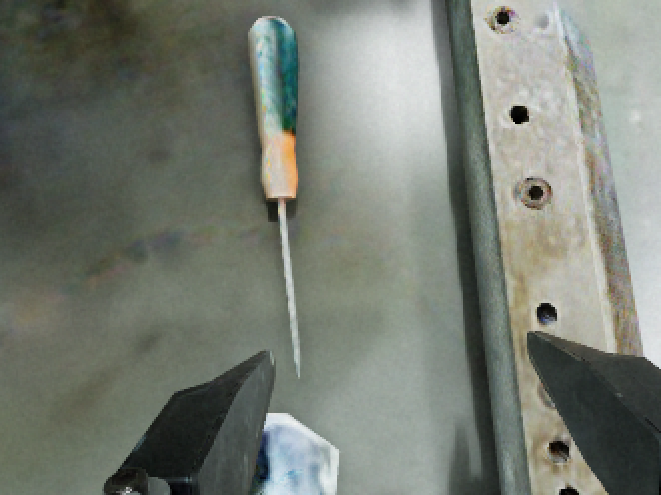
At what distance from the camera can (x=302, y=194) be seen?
20.4cm

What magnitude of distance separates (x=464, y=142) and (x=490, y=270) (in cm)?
5.5

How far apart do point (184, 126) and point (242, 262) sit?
61 mm

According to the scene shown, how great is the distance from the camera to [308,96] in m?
0.208

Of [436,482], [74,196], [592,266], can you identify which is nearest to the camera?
[592,266]

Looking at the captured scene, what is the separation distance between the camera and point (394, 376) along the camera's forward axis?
193 mm

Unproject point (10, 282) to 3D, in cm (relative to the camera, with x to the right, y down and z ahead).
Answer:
(-12.0, 1.2, 21.0)

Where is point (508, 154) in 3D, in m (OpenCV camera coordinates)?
(0.058, -0.030, 0.159)

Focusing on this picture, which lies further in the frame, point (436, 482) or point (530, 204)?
point (436, 482)

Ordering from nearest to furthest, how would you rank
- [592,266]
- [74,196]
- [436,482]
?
[592,266], [436,482], [74,196]

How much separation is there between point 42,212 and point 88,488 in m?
0.104

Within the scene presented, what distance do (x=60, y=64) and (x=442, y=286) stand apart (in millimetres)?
181

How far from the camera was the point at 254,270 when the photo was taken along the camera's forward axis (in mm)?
202

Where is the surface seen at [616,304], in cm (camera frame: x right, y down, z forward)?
(9.2, 1.8, 15.8)

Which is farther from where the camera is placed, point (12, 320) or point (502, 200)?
point (12, 320)

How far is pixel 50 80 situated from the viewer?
0.716 ft

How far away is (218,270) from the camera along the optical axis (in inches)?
8.01

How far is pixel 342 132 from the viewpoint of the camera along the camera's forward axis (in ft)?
0.674

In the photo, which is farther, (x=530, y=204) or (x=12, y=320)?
(x=12, y=320)

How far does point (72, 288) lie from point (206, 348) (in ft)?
0.186

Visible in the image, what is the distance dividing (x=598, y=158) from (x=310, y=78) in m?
0.116

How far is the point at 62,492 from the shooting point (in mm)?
199

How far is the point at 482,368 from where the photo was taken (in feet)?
0.627
